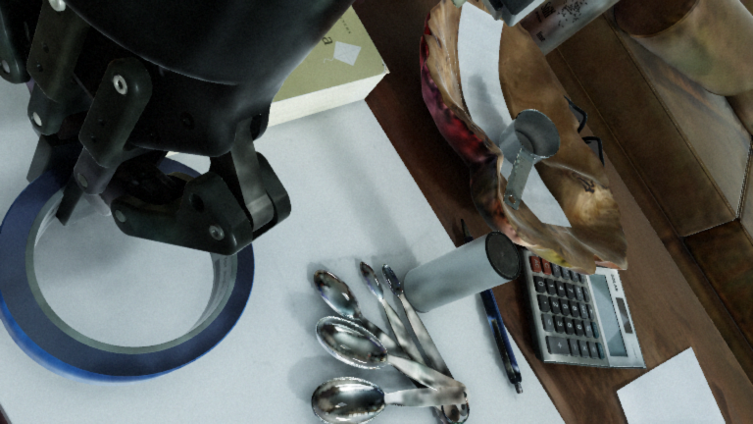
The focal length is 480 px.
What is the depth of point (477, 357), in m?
0.360
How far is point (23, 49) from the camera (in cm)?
15.6
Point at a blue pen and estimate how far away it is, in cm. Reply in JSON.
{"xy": [500, 341], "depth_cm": 36.9}
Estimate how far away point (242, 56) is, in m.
0.103
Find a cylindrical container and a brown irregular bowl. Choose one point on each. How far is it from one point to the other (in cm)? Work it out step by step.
Cylindrical container: at (498, 256), depth ≈ 28.9 cm
Brown irregular bowl: at (576, 160), depth ≈ 52.6 cm
Difference in the image plane ≈ 16.8 cm
Depth difference = 52.6 - 28.9 = 23.7 cm
Distance = sqrt(difference in the image plane^2 + depth difference^2) = sqrt(16.8^2 + 23.7^2) = 29.1 cm
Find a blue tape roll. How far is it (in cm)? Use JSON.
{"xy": [20, 312], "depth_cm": 16.0}
